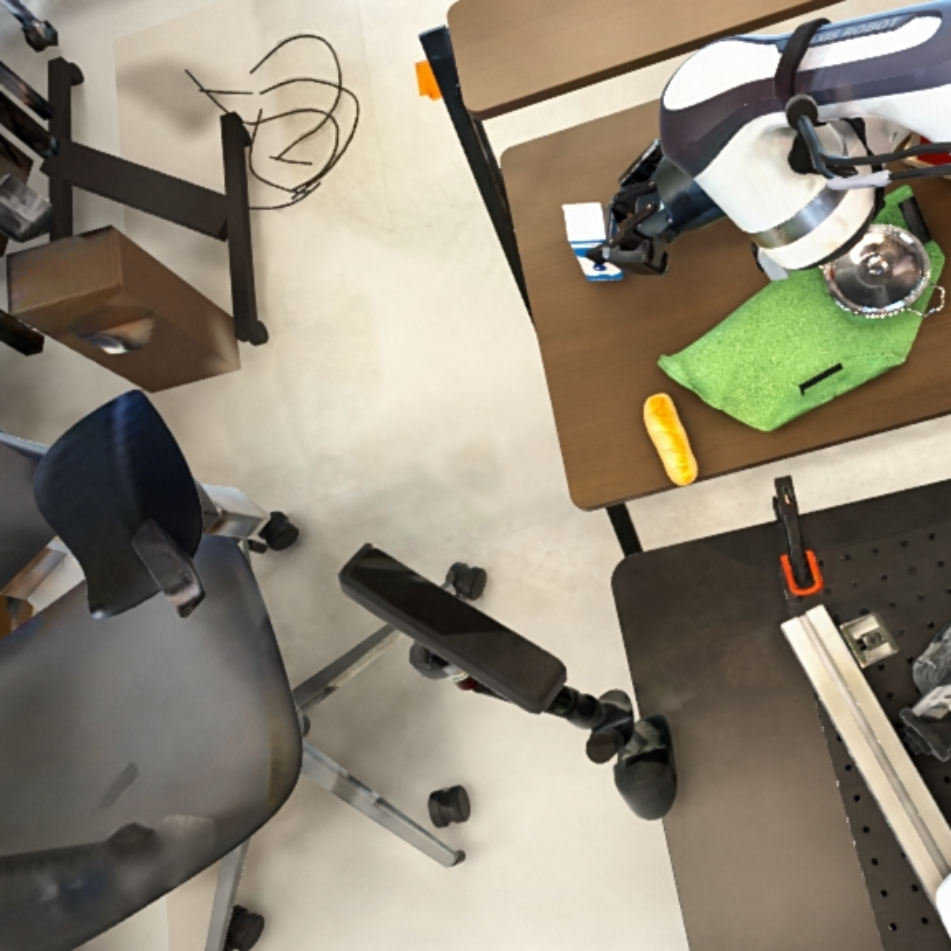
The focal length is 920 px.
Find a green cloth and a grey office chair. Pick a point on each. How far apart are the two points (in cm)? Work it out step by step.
Green cloth: pixel (796, 360), depth: about 92.5 cm
Grey office chair: pixel (75, 737), depth: about 117.4 cm
Difference across the image: about 97.6 cm
Depth difference = 117.4 - 92.5 = 24.9 cm
Straight-line distance = sqrt(difference across the image^2 + depth difference^2) = sqrt(97.6^2 + 24.9^2) = 100.7 cm
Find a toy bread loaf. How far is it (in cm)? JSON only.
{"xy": [667, 440], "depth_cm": 91.3}
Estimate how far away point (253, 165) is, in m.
2.045
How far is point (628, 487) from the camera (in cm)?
93.3
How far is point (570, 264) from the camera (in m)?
1.016
